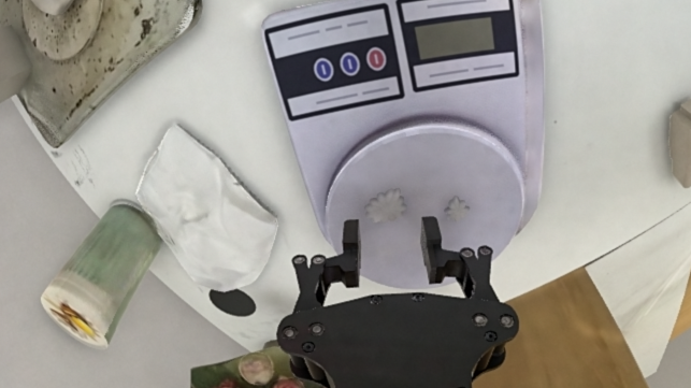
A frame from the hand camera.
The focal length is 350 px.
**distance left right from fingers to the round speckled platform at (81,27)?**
20.9 cm to the left

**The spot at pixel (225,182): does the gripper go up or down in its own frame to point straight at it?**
down

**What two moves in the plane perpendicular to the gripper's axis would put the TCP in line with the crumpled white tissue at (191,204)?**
15.2 cm to the left, 2.7 cm down

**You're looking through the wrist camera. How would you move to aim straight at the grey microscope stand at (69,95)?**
24.3 cm to the left, 7.6 cm up

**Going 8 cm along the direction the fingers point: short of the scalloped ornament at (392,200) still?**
nope

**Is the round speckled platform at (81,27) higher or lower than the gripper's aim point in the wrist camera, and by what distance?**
12.4 cm up

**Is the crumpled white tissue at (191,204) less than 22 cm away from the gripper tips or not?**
yep

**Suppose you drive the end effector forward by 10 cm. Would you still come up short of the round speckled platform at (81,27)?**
nope

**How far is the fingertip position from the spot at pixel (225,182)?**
14.1 cm

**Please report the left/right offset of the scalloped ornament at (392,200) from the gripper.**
0.3 cm to the right

